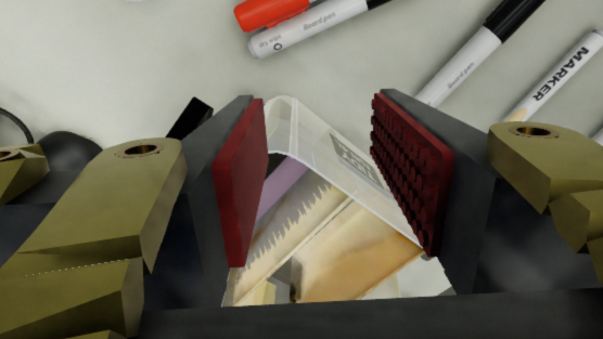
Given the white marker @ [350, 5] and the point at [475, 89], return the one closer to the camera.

white marker @ [350, 5]

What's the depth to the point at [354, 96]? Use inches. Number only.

10.9

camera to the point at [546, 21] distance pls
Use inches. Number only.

9.8

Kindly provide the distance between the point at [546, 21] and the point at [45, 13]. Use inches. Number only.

14.1

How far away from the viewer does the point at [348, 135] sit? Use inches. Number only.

11.6

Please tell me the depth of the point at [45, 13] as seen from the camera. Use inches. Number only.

9.5

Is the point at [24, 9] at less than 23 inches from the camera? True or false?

True

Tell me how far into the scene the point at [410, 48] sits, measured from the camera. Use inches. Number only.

10.1

